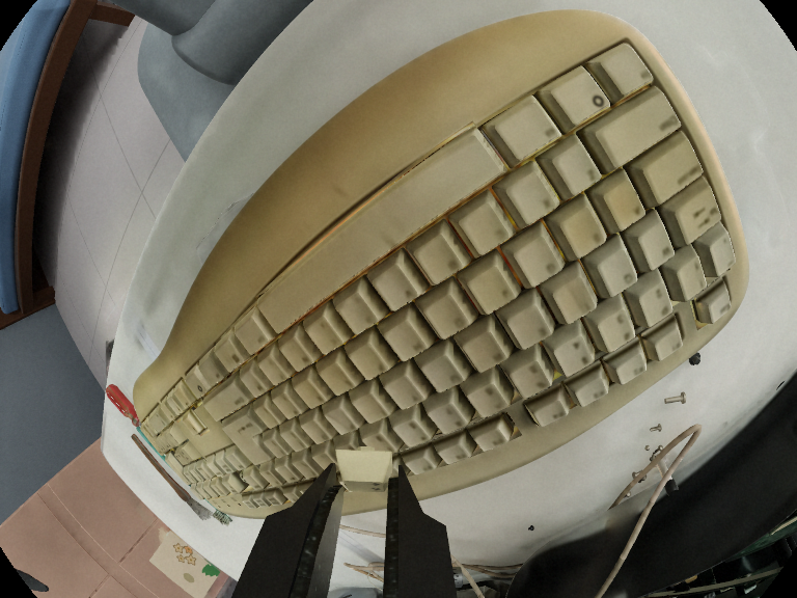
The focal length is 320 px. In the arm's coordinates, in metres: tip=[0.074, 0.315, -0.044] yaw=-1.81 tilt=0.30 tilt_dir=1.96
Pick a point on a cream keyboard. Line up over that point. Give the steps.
Cream keyboard: pixel (487, 345)
Spot straight below the gripper: (395, 401)
Gap right in the image: about 0.035 m
Gap up in the image: about 0.031 m
Image right, in the arm's axes = (cos(yaw), sin(yaw)) = (cos(-1.81), sin(-1.81)) = (-0.237, -0.972)
Image up, in the arm's axes = (-sin(yaw), cos(yaw)) = (0.972, -0.237)
Move = gap right * image right + gap up * image up = 0.035 * (-0.237, -0.972) + 0.031 * (0.972, -0.237) = (0.022, -0.041) m
New position = tip + move = (0.074, 0.315) + (0.022, -0.041) = (0.096, 0.274) m
Distance to move = sqrt(0.022^2 + (-0.041)^2) = 0.047 m
Lined up before the move (within 0.02 m)? 0.047 >= 0.02, so no
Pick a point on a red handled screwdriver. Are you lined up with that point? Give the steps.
Red handled screwdriver: pixel (111, 389)
Spot straight below the gripper: (395, 401)
Gap right in the image: about -0.336 m
Gap up in the image: about -0.096 m, after correcting for the viewing angle (in raw pixels, the point is above the landing spot)
Image right, in the arm's axes = (cos(yaw), sin(yaw)) = (cos(-1.81), sin(-1.81)) = (-0.237, -0.972)
Image up, in the arm's axes = (-sin(yaw), cos(yaw)) = (0.972, -0.237)
Move = gap right * image right + gap up * image up = -0.336 * (-0.237, -0.972) + (-0.096) * (0.972, -0.237) = (-0.014, 0.349) m
New position = tip + move = (0.074, 0.315) + (-0.014, 0.349) = (0.060, 0.664) m
Distance to move = sqrt((-0.014)^2 + 0.349^2) = 0.349 m
Lined up (within 0.02 m)? 0.349 >= 0.02, so no
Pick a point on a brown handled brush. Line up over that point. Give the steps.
Brown handled brush: pixel (197, 508)
Spot straight below the gripper: (395, 401)
Gap right in the image: about -0.275 m
Gap up in the image: about -0.275 m
Image right, in the arm's axes = (cos(yaw), sin(yaw)) = (cos(-1.81), sin(-1.81)) = (-0.237, -0.972)
Image up, in the arm's axes = (-sin(yaw), cos(yaw)) = (0.972, -0.237)
Move = gap right * image right + gap up * image up = -0.275 * (-0.237, -0.972) + (-0.275) * (0.972, -0.237) = (-0.202, 0.332) m
New position = tip + move = (0.074, 0.315) + (-0.202, 0.332) = (-0.128, 0.647) m
Distance to move = sqrt((-0.202)^2 + 0.332^2) = 0.389 m
Lined up before the move (within 0.02 m)? 0.389 >= 0.02, so no
